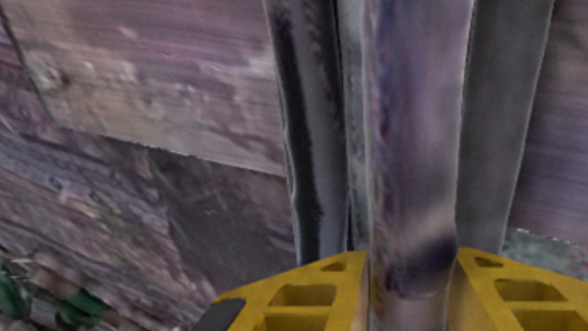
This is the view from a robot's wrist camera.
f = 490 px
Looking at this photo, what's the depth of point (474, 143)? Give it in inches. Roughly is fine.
6 inches

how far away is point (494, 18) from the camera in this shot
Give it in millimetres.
132 millimetres

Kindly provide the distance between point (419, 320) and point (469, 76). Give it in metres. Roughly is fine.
0.08 metres

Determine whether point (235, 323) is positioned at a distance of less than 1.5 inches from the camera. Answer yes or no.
no

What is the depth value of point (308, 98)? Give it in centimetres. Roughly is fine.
16 centimetres

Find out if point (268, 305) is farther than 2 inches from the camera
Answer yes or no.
yes

